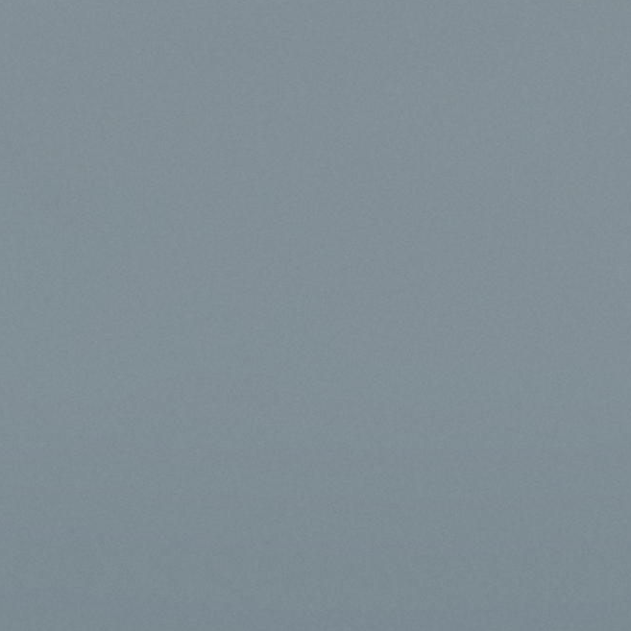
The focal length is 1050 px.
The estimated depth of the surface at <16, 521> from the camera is 1 inch.
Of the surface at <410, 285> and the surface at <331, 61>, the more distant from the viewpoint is the surface at <331, 61>.
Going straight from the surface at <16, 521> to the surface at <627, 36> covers 2 inches.
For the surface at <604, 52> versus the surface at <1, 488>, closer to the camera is the surface at <1, 488>.
